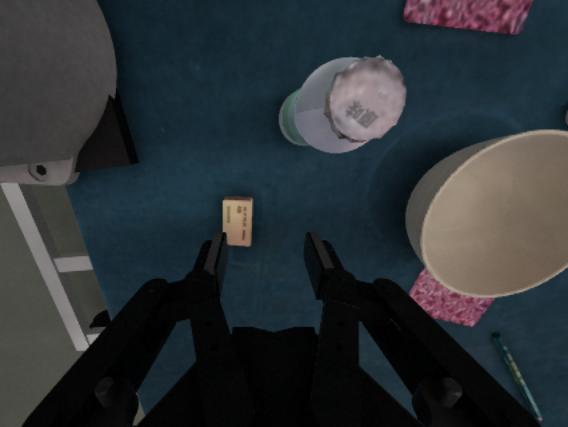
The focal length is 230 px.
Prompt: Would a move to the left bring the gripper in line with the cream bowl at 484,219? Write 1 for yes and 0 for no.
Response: 0

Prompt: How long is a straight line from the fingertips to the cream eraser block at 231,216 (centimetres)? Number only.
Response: 5.6

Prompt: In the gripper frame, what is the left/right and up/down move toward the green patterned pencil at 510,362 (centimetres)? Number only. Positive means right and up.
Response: (+27.2, -17.2)

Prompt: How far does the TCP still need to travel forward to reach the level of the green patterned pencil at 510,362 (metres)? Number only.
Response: 0.024

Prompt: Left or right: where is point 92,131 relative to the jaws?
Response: left

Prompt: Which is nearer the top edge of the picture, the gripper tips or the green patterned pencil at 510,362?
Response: the gripper tips

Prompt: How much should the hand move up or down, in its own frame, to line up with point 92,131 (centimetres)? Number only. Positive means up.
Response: +6.3

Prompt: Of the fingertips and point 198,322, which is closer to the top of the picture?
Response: the fingertips

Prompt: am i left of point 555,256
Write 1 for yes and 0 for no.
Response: 1

